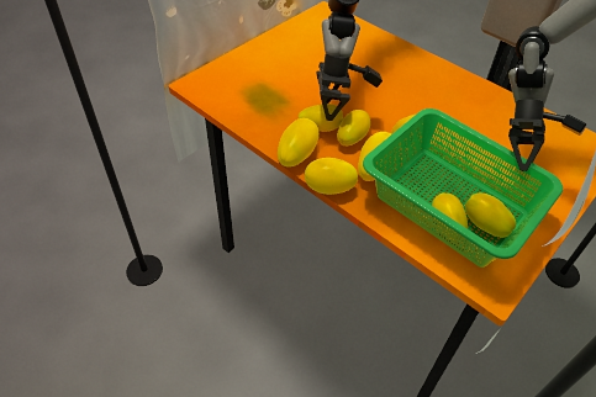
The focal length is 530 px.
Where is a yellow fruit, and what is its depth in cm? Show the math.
Pixel: (298, 142)
Edges: (285, 130), (309, 155)
Span in the image = sqrt((309 - 285)^2 + (155 - 130)^2) = 35 px
Physical span: about 7.7 cm
Distance = focal length * physical span / span in the image = 530 * 7.7 / 35 = 116.6 cm
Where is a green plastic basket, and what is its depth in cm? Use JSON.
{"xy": [427, 125], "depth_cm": 119.7}
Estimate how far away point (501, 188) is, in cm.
114.4
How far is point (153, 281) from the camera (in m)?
1.780
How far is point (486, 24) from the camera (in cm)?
145.8
